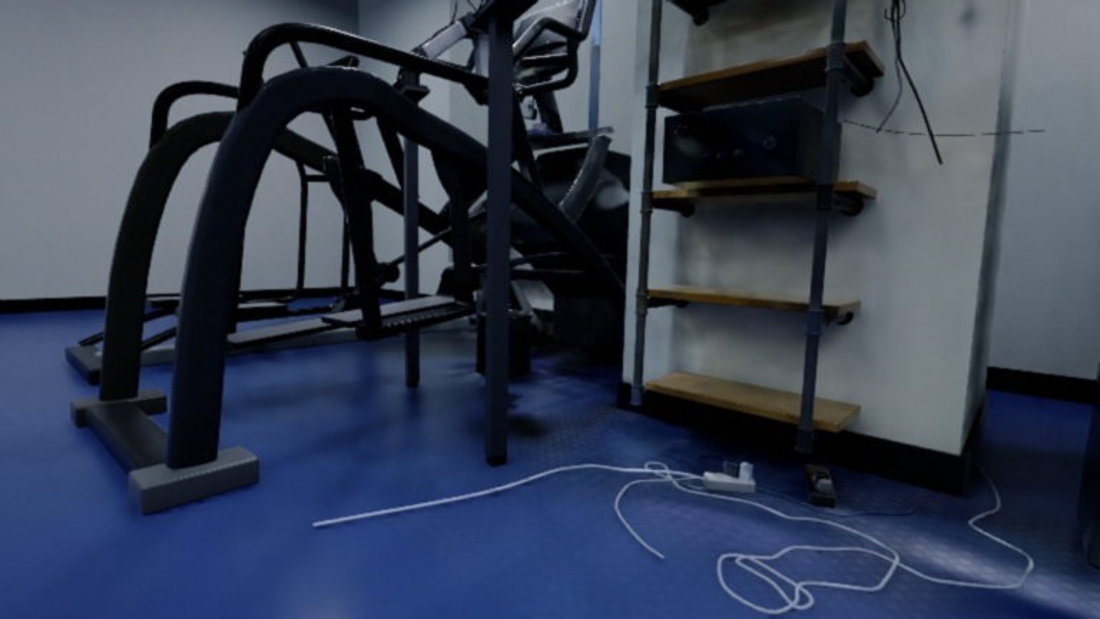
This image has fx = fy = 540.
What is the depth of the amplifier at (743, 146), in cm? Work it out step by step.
Physical size ≈ 17.7 cm
Edge pixels: (741, 104), (745, 186)
Size in pixels = √((745 − 741)² + (186 − 104)²) = 82 px
Depth = focal length × physical size ÷ size in pixels = 540 × 17.7 ÷ 82 = 116.6 cm
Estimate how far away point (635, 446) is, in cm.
145.9
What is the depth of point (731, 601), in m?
0.82
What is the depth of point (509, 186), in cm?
123.9
